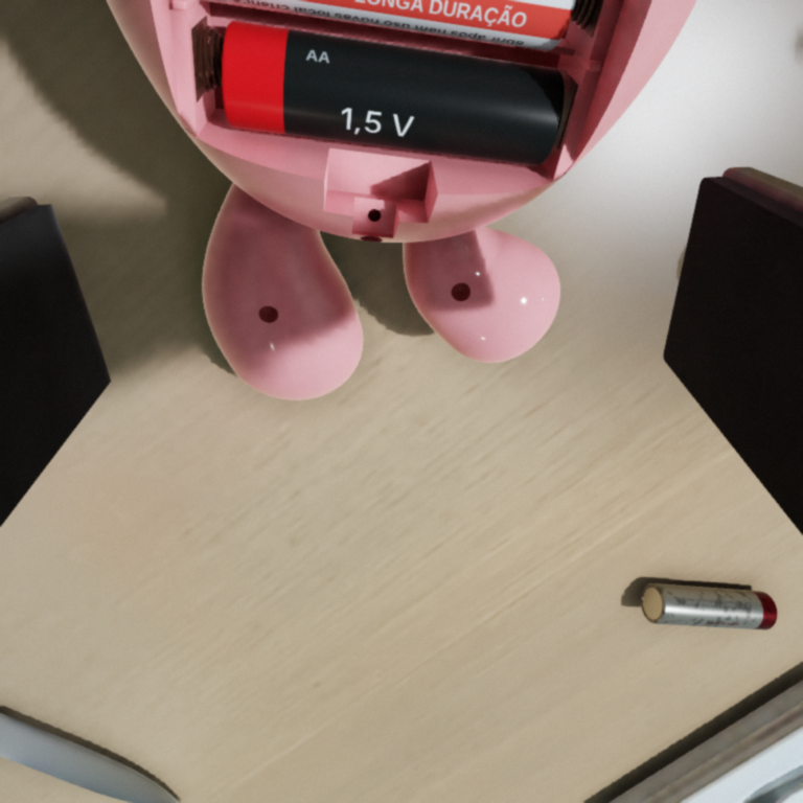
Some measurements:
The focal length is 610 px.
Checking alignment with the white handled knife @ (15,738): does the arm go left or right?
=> The white handled knife @ (15,738)? left.
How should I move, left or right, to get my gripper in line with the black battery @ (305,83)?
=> Going by the photo, left.
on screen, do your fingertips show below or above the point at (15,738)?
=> In the 2D image, the fingertips are above the point at (15,738).
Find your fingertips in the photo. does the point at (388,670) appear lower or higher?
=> In the photo, the point at (388,670) appears lower than the fingertips.
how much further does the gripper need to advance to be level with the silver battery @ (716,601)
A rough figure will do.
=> The silver battery @ (716,601): 0.06 m.
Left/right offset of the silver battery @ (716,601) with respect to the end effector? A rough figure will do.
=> My estimate is 0.12 m right.
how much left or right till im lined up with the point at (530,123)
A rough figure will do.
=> Roughly 0.02 m right for the point at (530,123).
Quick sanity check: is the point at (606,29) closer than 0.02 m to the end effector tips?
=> no
